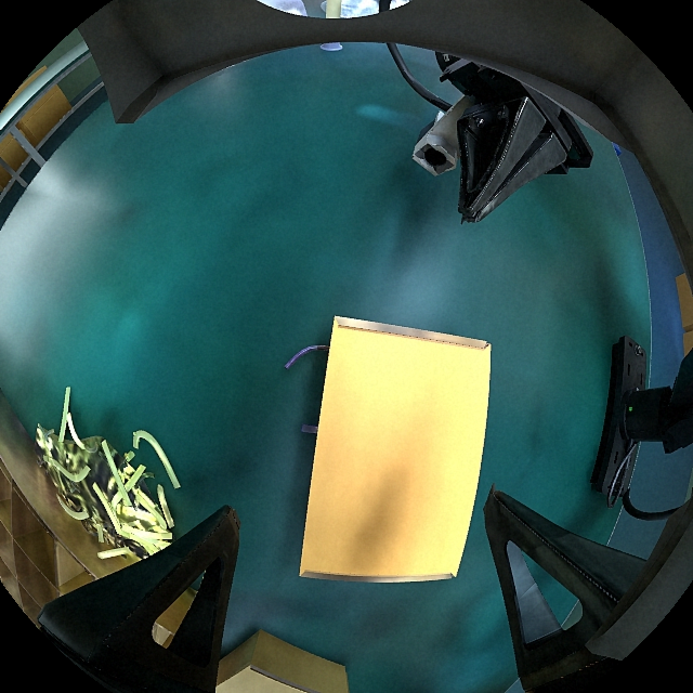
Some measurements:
Q: How far off is the surface at column 337, row 375 from the surface at column 248, row 652 (m)? Answer in JSON.
A: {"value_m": 0.278}
Q: What's the depth of the cardboard box at column 370, row 454 in this frame (m)? Answer in JSON.
A: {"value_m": 0.165}
Q: Give me the range from the camera to the pale yellow-green strip at column 156, row 446. (Unit: m) Answer in JSON.
A: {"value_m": 0.205}
Q: If I'm looking through this camera, how far away is the surface at column 67, row 447 (m)? Answer in JSON.
A: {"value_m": 0.182}
Q: Report the depth value at the surface at column 248, row 652. (Unit: m) Answer in JSON.
A: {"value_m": 0.145}
Q: Can you tell how far the surface at column 260, row 641 is from the camera (m)? Answer in JSON.
A: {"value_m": 0.158}
